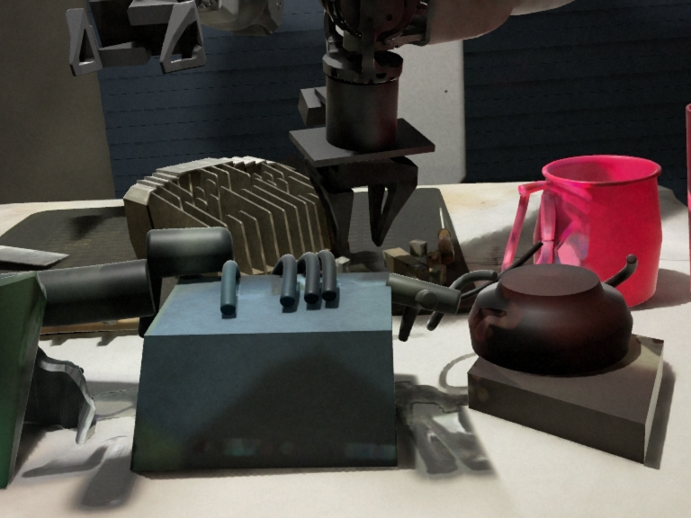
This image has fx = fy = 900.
Taking depth into account, what's the distance between the brown handled screwdriver at (447, 236) and the surface at (459, 132)?
Answer: about 37.5 centimeters
Please tell me the depth of the dark maroon rounded container at (578, 337) as seen from the camera.
Answer: about 55.5 centimeters
Which is nearer to the camera, would you say: the blue-grey box at (270, 365) or the surface at (420, 251)?
Answer: the blue-grey box at (270, 365)
Estimate depth: the surface at (459, 132).
Answer: about 123.9 centimeters
The surface at (562, 257) vs the brown handled screwdriver at (447, 236): is the first one farther from the camera? True or false?
Answer: false
Is the surface at (44, 372) nearer the camera than the surface at (336, 183), or is it the reverse?
Answer: the surface at (44, 372)
